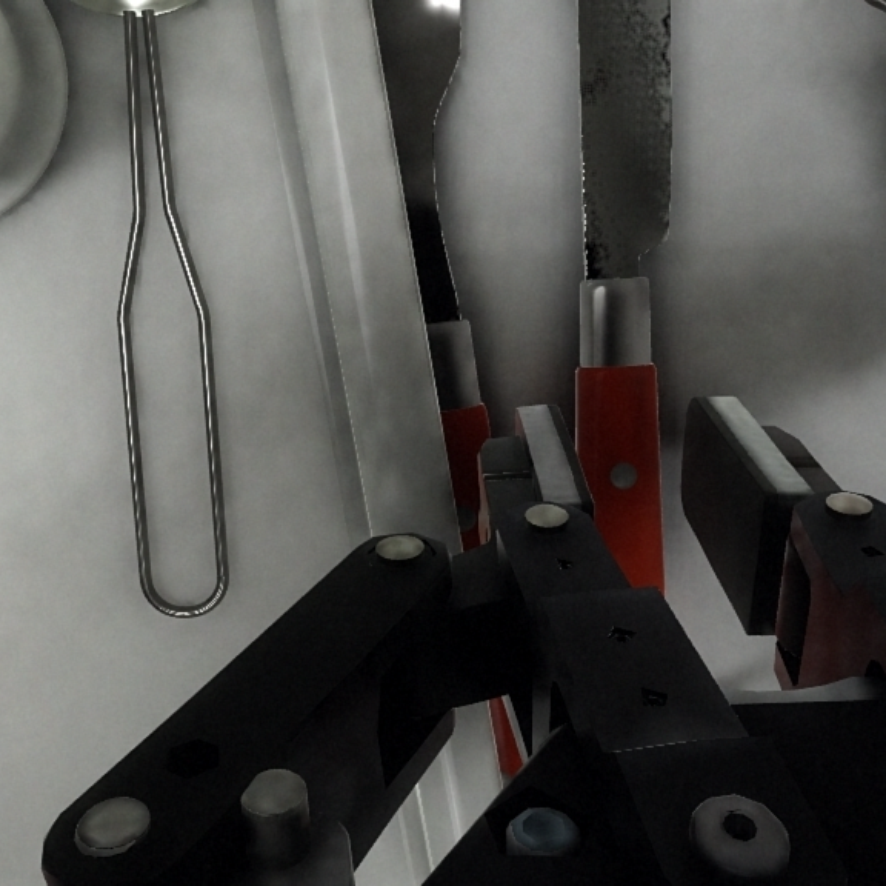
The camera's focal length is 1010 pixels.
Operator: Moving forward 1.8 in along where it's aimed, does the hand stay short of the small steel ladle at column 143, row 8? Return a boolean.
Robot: false
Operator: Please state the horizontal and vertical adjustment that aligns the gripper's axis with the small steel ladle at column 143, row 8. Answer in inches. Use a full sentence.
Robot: To center the small steel ladle at column 143, row 8 on the tool axis, the gripper moves 3.1 in left and 2.7 in up.
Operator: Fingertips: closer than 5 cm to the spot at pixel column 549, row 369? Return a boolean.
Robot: true
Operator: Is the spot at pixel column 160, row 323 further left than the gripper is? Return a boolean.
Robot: true
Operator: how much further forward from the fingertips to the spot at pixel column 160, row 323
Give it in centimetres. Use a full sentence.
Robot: Counting only the direction the gripper points, the spot at pixel column 160, row 323 is ahead of the jaw tips by 1.8 cm.
